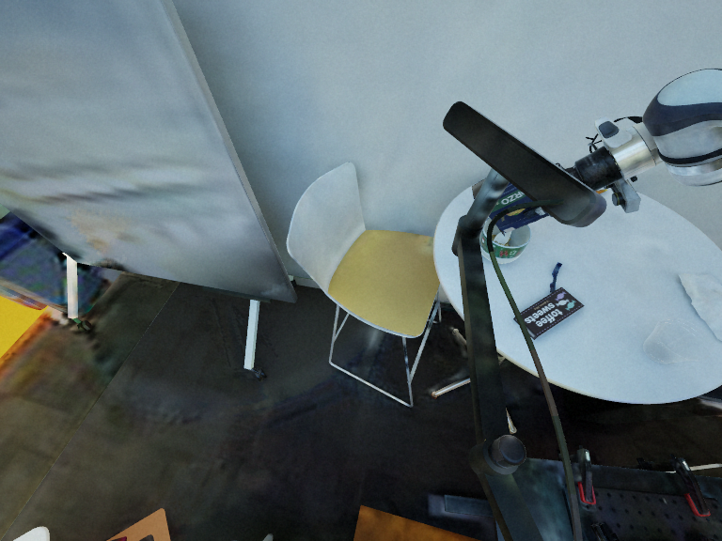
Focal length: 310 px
Input: Need depth of the small clear cup at <674, 337> from the camera. Report lengths in cm.
Output: approximately 66.3 cm
Input: Tell me how far into the scene point <595, 281> sits, measured from the camera. Report lengths in cm.
Output: approximately 78.9 cm
Input: What's the as-the-crow-flies distance from the small clear cup at <674, 337> to the candy package at <551, 306>, in cm?
Output: approximately 24.1 cm
Input: the depth at the candy package at <551, 306>, in cm?
Output: approximately 73.2 cm
Input: What distance is point <534, 271> from the camera at, in cm?
Output: approximately 81.8 cm
Input: What depth does the camera see point <647, 480> at, in cm?
Output: approximately 67.6 cm
Input: Which would the camera see as farther away: the seat at <365, 265> or point <498, 153>?
Output: the seat at <365, 265>
Input: What is the distance between the camera and point <409, 241>, in cm?
Output: approximately 128.6 cm
